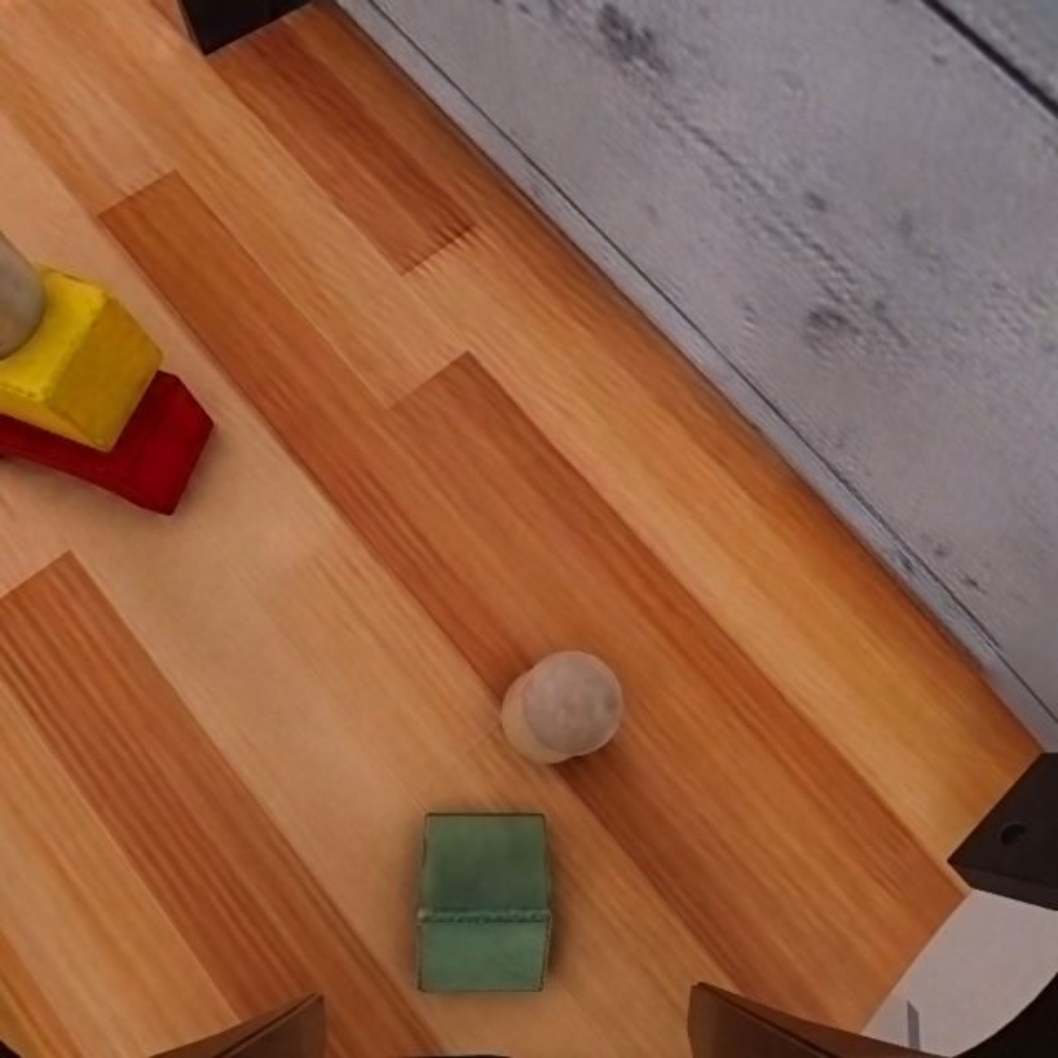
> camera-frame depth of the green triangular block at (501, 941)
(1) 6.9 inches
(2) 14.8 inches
1
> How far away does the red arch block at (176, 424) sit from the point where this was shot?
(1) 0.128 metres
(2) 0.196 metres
2
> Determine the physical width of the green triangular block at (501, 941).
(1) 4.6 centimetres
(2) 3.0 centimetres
2
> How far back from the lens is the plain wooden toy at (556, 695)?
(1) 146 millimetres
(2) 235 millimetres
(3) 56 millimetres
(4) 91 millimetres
1
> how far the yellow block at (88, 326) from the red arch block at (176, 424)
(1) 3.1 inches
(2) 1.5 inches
2
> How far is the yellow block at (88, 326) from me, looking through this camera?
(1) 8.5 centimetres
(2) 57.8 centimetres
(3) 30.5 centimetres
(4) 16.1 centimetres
4
